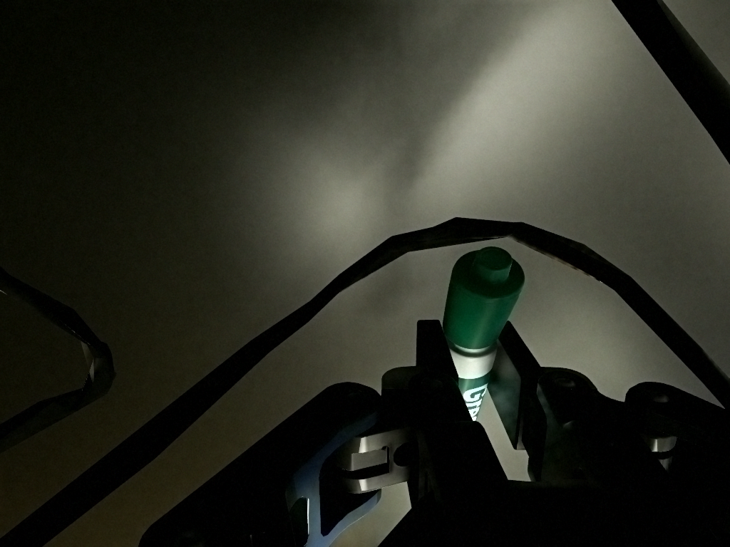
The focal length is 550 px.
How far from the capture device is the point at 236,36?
0.580 ft

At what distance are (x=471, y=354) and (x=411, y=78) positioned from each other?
0.317ft

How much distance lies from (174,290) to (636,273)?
0.210 metres

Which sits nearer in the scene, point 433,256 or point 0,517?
point 433,256

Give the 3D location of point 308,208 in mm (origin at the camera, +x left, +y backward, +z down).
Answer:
(23, -221, -26)

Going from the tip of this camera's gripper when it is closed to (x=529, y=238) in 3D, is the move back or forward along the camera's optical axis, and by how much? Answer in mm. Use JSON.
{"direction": "back", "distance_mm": 78}

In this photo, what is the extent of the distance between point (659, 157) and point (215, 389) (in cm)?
20.2

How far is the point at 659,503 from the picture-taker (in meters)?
0.083

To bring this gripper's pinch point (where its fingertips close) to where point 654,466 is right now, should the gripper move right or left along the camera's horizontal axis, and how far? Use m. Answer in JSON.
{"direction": "right", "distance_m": 0.018}

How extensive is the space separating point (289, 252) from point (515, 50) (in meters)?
0.118

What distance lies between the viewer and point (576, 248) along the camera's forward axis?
95 mm

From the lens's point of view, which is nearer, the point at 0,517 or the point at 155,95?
the point at 155,95

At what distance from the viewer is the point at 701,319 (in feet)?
0.886

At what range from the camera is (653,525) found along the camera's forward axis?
0.260ft

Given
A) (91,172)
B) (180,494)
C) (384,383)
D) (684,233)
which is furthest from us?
(180,494)

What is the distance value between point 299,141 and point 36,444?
262 mm

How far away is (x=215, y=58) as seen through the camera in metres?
0.181

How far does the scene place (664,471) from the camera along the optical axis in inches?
3.55

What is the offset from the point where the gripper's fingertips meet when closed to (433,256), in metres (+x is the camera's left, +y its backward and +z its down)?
(0.000, -0.067, -0.031)

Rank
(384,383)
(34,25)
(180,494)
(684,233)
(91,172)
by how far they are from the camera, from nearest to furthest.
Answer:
(384,383) → (34,25) → (91,172) → (684,233) → (180,494)

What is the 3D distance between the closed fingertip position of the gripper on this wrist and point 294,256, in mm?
95

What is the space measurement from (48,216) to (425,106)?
156 millimetres

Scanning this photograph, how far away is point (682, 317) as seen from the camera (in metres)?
0.269

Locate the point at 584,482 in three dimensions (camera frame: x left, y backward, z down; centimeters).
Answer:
(-4.0, -10.0, 3.8)

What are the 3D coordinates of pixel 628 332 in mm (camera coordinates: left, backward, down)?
(-132, -275, 30)

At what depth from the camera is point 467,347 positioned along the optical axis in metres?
0.150
